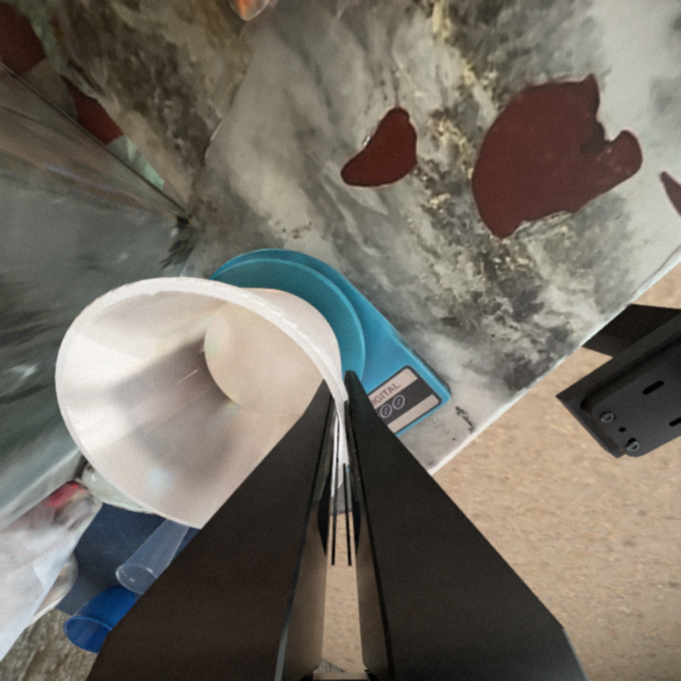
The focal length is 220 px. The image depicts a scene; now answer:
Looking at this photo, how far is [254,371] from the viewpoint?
0.150 meters

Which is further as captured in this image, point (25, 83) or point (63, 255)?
point (25, 83)

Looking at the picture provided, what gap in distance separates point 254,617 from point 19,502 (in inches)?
14.18

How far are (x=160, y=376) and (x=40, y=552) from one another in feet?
1.341

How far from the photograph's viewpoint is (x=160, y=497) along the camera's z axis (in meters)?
0.099

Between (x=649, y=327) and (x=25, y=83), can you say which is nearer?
(x=25, y=83)

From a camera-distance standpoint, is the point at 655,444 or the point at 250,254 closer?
the point at 250,254

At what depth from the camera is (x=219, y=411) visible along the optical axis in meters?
0.144

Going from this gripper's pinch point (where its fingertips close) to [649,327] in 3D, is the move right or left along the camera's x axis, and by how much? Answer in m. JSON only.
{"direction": "right", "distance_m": 0.283}

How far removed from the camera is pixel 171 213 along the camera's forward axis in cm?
15.1

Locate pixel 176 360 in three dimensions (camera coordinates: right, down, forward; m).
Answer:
(-0.091, 0.011, 0.125)

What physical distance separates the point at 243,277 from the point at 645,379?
0.309m

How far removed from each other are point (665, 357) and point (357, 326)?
23.7 centimetres

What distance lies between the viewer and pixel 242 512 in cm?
3.8

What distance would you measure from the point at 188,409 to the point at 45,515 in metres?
0.390

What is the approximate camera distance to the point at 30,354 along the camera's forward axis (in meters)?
0.127

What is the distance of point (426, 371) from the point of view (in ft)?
0.584

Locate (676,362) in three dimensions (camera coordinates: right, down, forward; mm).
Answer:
(252, 16, 168)

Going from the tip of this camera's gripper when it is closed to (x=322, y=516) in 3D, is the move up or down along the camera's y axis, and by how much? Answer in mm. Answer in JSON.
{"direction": "down", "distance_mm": 39}

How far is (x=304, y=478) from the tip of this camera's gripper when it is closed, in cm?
5.7

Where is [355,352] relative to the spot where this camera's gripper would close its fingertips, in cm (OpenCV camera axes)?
(1.1, -1.0, 5.5)

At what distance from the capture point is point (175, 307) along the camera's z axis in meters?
0.096

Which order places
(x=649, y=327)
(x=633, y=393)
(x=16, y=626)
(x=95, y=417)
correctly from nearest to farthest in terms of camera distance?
(x=95, y=417) < (x=633, y=393) < (x=649, y=327) < (x=16, y=626)

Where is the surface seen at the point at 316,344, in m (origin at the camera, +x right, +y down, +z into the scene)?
(-0.008, 0.001, 0.069)

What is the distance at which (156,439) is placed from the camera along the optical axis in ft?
0.360

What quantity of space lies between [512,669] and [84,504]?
54.0 centimetres

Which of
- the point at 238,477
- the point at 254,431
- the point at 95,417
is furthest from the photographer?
the point at 254,431
